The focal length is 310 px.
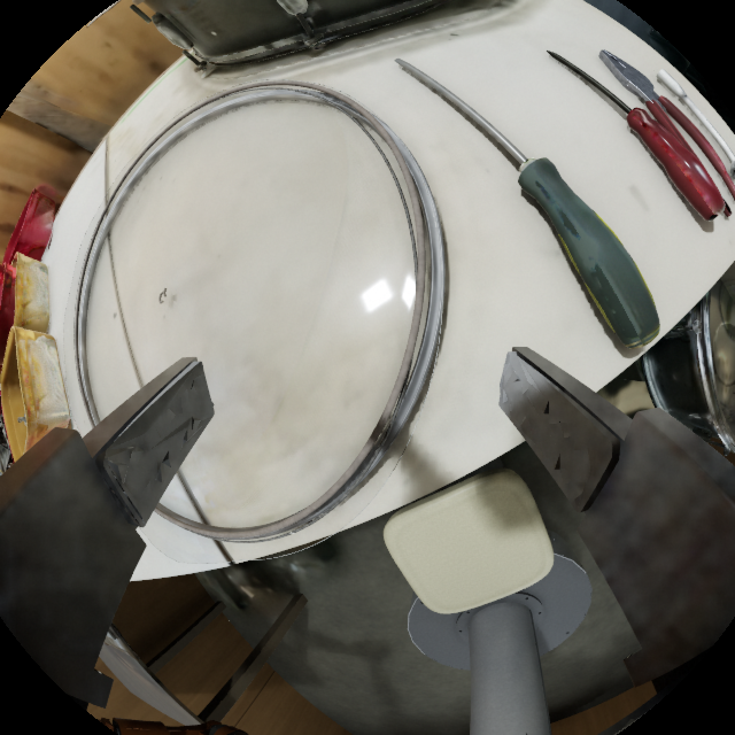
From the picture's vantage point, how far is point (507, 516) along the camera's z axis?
18.92 inches

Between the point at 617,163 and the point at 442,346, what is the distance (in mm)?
188

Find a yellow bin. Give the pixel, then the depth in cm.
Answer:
(35, 316), 26.8 cm

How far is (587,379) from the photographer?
14.3 centimetres

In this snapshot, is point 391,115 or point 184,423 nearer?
point 184,423

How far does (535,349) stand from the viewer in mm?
150

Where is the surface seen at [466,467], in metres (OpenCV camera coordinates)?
(0.056, 0.057, 0.161)

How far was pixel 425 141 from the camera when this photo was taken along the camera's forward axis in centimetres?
16.1

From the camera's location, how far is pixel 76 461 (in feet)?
0.09

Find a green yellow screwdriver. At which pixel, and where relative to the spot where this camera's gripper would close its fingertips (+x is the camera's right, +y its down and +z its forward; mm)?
(590,234), offset (114, -70, 44)

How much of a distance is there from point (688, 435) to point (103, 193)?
0.53 metres

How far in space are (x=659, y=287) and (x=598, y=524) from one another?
189 mm

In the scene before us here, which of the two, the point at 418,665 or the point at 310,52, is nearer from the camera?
the point at 310,52

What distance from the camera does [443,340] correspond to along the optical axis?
0.16 m

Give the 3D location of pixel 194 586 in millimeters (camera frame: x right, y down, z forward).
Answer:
(-999, 1264, 1250)

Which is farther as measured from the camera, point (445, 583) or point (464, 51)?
point (445, 583)

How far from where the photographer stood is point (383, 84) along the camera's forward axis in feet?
0.54

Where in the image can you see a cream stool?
[448, 532]

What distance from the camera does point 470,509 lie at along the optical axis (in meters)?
0.50
